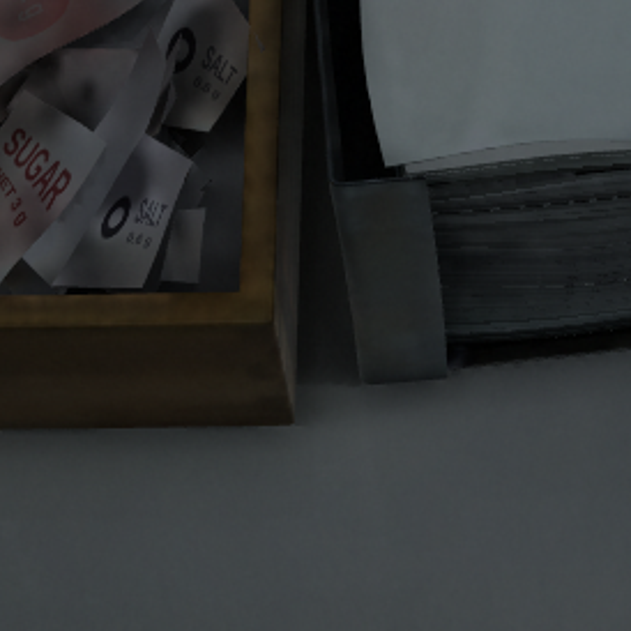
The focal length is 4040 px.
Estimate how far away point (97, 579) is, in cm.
94.0
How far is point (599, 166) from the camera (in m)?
0.881
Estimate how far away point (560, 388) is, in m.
0.959
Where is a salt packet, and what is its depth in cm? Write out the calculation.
Pixel: (162, 169)
Edge pixels: (96, 287), (177, 152)
Apparent size = sqrt((177 - 96)^2 + (287 - 152)^2) = 157 px
Real size: about 3.6 cm
Depth = focal length * real size / apparent size = 4040 * 3.6 / 157 = 92.6 cm
